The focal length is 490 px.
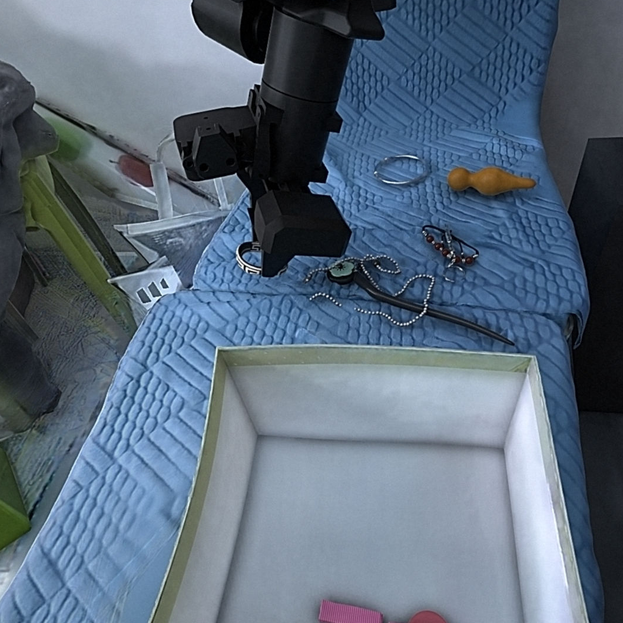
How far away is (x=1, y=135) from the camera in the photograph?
0.571 meters

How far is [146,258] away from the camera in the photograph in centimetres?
82.2

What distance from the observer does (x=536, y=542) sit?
24.9cm

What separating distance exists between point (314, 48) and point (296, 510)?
0.986 ft

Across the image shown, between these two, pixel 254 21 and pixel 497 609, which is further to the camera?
pixel 254 21

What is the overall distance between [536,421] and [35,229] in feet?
2.219

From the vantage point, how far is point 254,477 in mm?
353

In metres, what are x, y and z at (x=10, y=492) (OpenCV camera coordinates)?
(-0.463, 0.278, 0.784)

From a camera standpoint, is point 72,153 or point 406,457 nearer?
point 406,457

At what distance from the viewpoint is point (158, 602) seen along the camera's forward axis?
21.1 cm

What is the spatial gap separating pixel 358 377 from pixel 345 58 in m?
0.212

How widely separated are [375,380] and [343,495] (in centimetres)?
8.9

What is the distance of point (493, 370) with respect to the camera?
27.3cm

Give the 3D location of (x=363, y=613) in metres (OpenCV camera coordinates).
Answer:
(0.029, 0.170, 0.284)

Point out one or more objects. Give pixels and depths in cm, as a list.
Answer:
- black hair stick (348, 275): 45.8 cm

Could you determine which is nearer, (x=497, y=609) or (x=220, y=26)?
(x=497, y=609)

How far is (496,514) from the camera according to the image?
0.312m

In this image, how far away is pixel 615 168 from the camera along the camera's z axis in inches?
21.32
